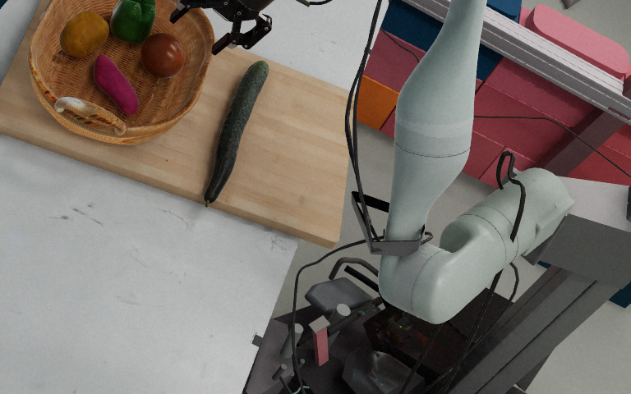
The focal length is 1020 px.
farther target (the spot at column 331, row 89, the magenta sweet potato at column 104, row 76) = The spot at column 331, row 89
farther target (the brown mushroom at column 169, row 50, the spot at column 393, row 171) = The brown mushroom at column 169, row 50
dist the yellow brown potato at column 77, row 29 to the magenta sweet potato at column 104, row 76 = 9 cm
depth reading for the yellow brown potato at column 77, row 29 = 158 cm
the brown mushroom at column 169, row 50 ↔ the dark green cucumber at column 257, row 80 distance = 17 cm
